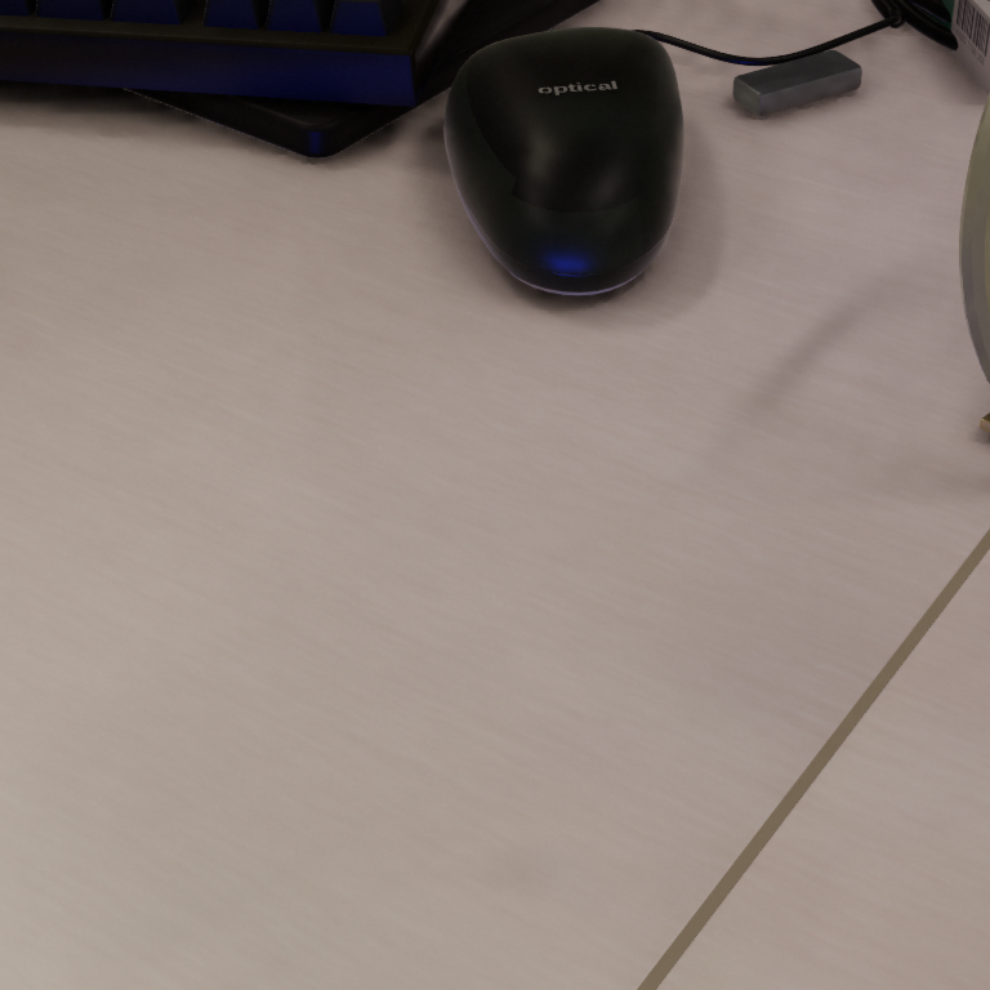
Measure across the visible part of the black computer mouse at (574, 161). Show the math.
Real span ≈ 6.2 cm
Opposite edges: (448, 161), (684, 161)
Span in pixels = 684 - 448 = 236 px
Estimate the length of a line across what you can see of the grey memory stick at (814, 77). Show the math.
Real span ≈ 3.8 cm
Opposite edges: (734, 100), (859, 65)
Span in pixels = sqrt((859 - 734)^2 + (100 - 65)^2) = 130 px
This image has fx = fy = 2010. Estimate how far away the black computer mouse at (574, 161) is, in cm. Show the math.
Distance from the camera = focal length * real span / span in pixels = 2010 * 6.2 / 236 = 52.8 cm
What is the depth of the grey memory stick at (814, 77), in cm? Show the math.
Distance from the camera = focal length * real span / span in pixels = 2010 * 3.8 / 130 = 58.8 cm
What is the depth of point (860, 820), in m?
0.363
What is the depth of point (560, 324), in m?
0.495
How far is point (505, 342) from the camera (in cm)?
48.9
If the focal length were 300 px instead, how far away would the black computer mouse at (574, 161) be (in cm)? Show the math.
Distance from the camera = focal length * real span / span in pixels = 300 * 6.2 / 236 = 7.9 cm
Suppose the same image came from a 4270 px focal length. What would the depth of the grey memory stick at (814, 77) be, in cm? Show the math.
Distance from the camera = focal length * real span / span in pixels = 4270 * 3.8 / 130 = 124.8 cm
